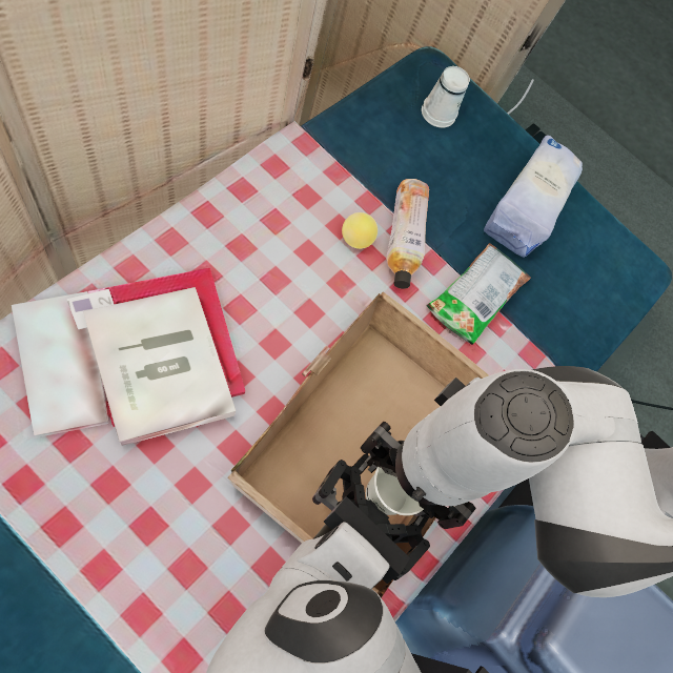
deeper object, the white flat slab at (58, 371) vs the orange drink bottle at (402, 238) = the orange drink bottle
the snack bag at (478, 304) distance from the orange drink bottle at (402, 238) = 175 millimetres
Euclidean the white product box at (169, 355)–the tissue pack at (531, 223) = 656 millimetres
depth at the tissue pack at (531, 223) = 1103 millimetres
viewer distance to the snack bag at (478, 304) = 1084 millimetres
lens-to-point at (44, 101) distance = 968 millimetres
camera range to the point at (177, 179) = 1276 millimetres
